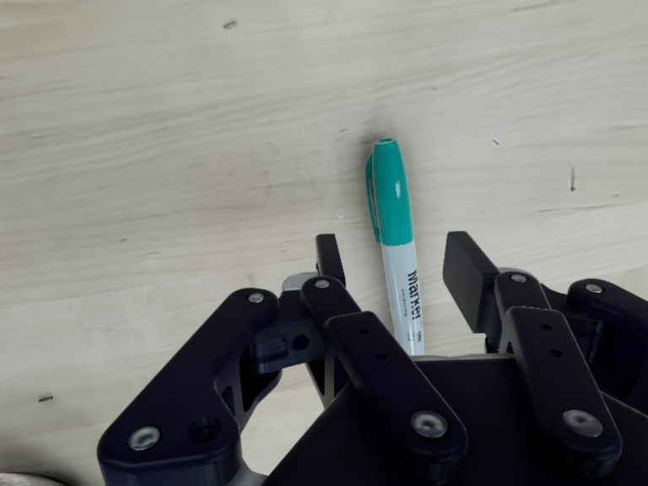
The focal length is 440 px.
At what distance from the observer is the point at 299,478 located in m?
0.07

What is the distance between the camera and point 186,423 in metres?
0.08

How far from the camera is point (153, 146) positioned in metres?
0.21

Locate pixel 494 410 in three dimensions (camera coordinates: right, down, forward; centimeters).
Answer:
(3.3, 3.2, 8.4)

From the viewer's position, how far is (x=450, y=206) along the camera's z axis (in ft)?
0.77

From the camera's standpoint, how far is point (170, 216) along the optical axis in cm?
22.1

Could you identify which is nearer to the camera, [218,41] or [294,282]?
[294,282]

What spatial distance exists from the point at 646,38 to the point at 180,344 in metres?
0.28

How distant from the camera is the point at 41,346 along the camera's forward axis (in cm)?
24.0

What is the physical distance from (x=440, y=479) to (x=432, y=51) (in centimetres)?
18.8

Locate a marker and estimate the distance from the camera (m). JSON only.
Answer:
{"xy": [405, 299], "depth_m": 0.227}

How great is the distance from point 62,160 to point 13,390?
0.14 metres

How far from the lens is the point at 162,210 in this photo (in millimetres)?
219

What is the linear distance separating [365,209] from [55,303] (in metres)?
0.17

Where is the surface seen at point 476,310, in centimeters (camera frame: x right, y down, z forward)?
(4.8, 2.1, 13.9)

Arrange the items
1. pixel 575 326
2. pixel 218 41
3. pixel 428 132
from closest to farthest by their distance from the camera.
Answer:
1. pixel 575 326
2. pixel 218 41
3. pixel 428 132

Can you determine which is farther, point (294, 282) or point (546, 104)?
point (546, 104)

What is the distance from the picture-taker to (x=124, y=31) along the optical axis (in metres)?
0.19
